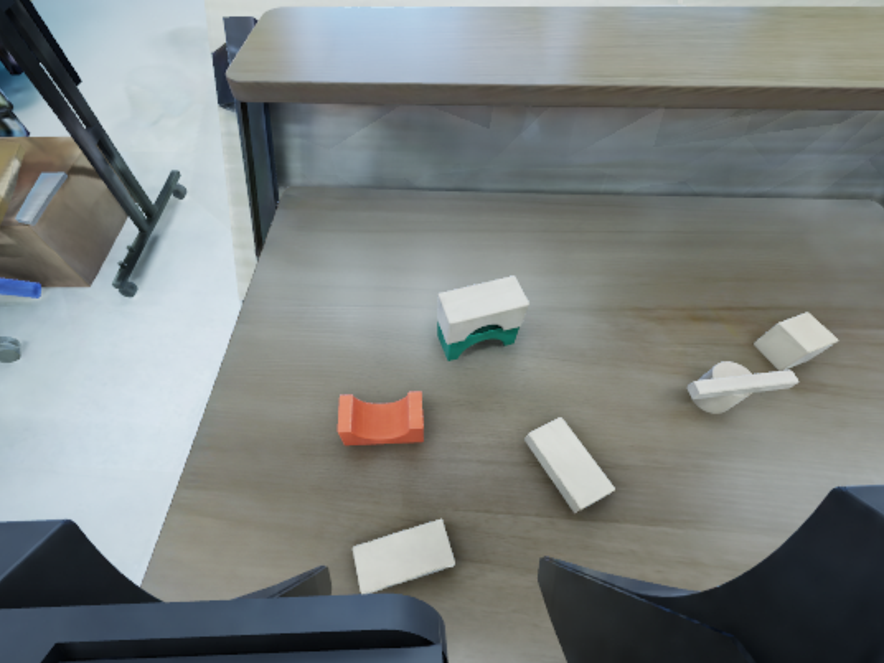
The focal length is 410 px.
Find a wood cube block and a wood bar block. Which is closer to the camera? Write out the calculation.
Wood cube block: pixel (789, 342), depth: about 31.6 cm
Wood bar block: pixel (766, 385), depth: about 28.0 cm
Compare the depths: 28.0 < 31.6
Answer: wood bar block
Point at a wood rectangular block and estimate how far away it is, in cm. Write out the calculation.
Pixel: (556, 454)
Opposite edges: (543, 425), (595, 501)
Apparent size = sqrt((595 - 543)^2 + (501 - 425)^2) = 92 px
True size: about 6.0 cm
Depth = focal length * true size / apparent size = 410 * 6.0 / 92 = 26.7 cm
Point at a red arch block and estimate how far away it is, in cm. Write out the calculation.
Pixel: (393, 419)
Opposite edges: (338, 420), (421, 416)
Apparent size = sqrt((421 - 338)^2 + (420 - 416)^2) = 83 px
True size: about 5.9 cm
Depth = focal length * true size / apparent size = 410 * 5.9 / 83 = 29.1 cm
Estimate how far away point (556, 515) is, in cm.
28.0
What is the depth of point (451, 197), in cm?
44.9
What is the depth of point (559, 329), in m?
0.357
